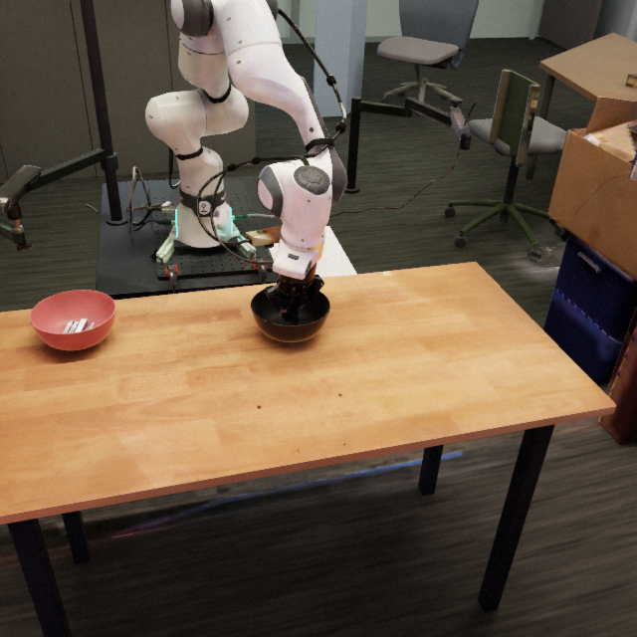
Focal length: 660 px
In the actual world, the green swivel chair at x=527, y=129 is how far from the point at x=201, y=274? I need it in meters. Leave out the unit.
1.88
Work out how far the point at x=523, y=552 is from the camera's viewpoint. I need it in meters. Leave out the unit.
1.88
Which is further into the scene, the point at x=303, y=377 or the green swivel chair at x=527, y=129?
green swivel chair at x=527, y=129
What distance is there between the point at x=514, y=591 and the pink bowl at x=102, y=312? I need it in meters. Leave out the unit.
1.28
Of the point at x=201, y=274 and the pink bowl at x=102, y=312, which sits deeper in the scene?
point at x=201, y=274
Taking 2.4 metres as the threshold, is the point at x=12, y=494 beyond it from the camera? (Y/N)
N.
What's the range from the camera to the point at x=105, y=196? I need it in meters. Leave out the unit.
2.09
What's the camera's distance to the point at x=514, y=591? I need it in meters. Leave out the unit.
1.77
